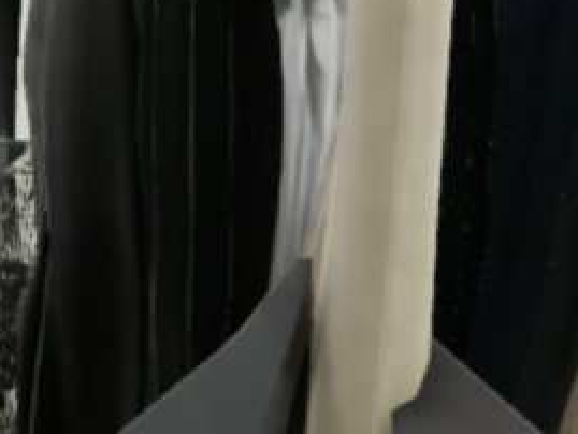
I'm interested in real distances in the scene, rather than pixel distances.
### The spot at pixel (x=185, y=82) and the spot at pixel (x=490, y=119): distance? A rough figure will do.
I get 0.32 metres.

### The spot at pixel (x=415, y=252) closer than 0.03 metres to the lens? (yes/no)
No

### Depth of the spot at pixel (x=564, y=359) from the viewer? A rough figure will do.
Roughly 0.73 metres from the viewpoint.

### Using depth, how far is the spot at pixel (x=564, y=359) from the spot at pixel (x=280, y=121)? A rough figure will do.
Looks like 0.48 metres.

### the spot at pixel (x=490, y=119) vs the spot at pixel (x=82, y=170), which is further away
The spot at pixel (x=490, y=119) is the more distant one.

